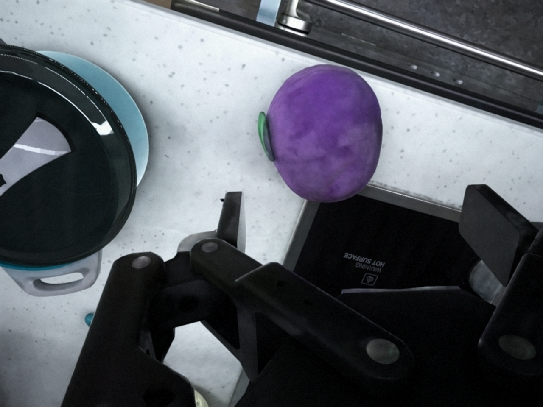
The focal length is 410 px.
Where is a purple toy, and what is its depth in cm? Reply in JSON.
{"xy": [324, 109], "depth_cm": 21.3}
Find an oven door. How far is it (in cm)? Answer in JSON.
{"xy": [479, 51], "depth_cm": 53.5}
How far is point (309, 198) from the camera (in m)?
0.250
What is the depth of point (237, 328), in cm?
11.8
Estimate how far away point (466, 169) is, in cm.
29.5
